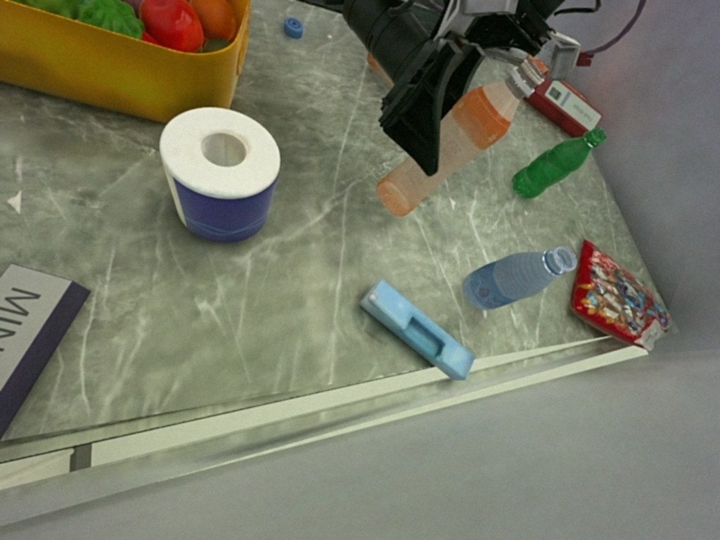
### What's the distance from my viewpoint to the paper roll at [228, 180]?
About 0.279 metres.

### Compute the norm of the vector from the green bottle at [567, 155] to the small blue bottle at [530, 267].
I'd say 0.273 metres.

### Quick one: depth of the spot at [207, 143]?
The depth is 0.294 metres.

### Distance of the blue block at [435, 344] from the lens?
It's about 0.404 metres away.

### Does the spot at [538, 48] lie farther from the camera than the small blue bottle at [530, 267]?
yep

